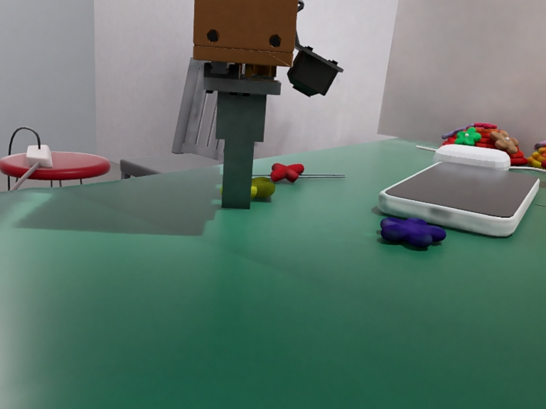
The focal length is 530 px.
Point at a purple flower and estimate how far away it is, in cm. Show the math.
Pixel: (414, 226)
Opposite edges: (380, 224), (444, 238)
Span in the image = sqrt((444 - 380)^2 + (238 - 224)^2) = 66 px
Actual span ≈ 3.2 cm
Depth = focal length * actual span / span in the image = 530 * 3.2 / 66 = 25.7 cm
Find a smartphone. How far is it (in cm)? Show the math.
Pixel: (439, 197)
Opposite edges: (391, 186), (528, 207)
Span in the image = sqrt((528 - 391)^2 + (207 - 186)^2) = 139 px
Actual span ≈ 8.0 cm
Depth = focal length * actual span / span in the image = 530 * 8.0 / 139 = 30.5 cm
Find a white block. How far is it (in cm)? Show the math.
Pixel: (43, 153)
Opposite edges: (26, 156), (51, 156)
Span in the image = 51 - 26 = 25 px
Actual span ≈ 7.3 cm
Depth = focal length * actual span / span in the image = 530 * 7.3 / 25 = 154.8 cm
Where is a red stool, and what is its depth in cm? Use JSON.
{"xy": [77, 167], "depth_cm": 163.0}
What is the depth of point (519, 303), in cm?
20.1
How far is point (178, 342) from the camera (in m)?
0.156
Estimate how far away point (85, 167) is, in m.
1.642
